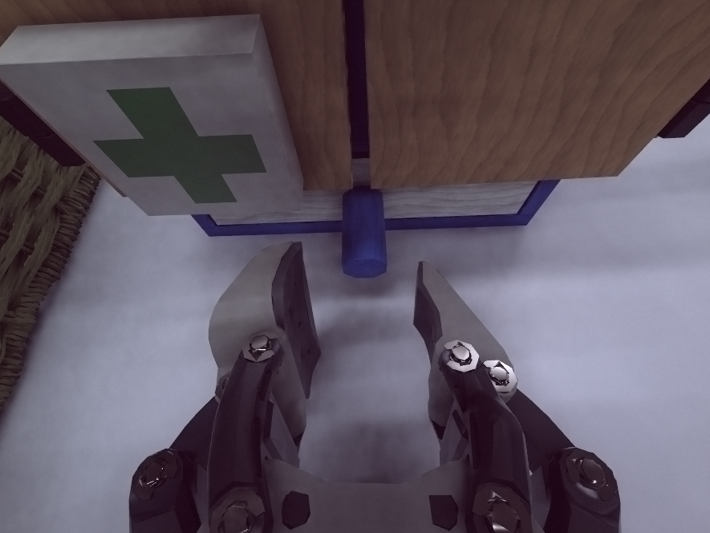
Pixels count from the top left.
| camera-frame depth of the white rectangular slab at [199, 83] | 6.2 cm. |
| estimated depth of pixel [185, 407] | 13.6 cm. |
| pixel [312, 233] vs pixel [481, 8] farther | Pixel [312, 233]. |
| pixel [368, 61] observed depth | 7.2 cm. |
